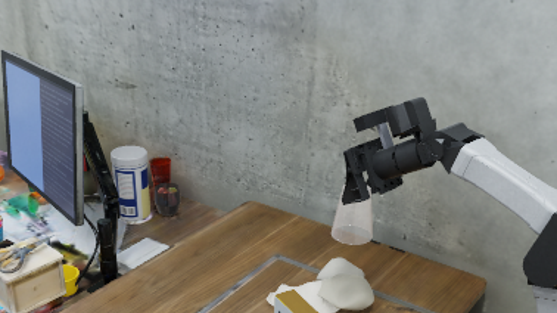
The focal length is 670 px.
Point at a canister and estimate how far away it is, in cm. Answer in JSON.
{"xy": [125, 172], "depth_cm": 199.6}
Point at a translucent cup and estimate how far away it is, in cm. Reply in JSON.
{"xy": [357, 231], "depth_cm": 133.0}
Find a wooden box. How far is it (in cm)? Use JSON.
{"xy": [34, 282], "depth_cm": 156.2}
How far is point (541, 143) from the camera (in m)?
1.460
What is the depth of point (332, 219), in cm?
189.7
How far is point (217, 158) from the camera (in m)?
2.078
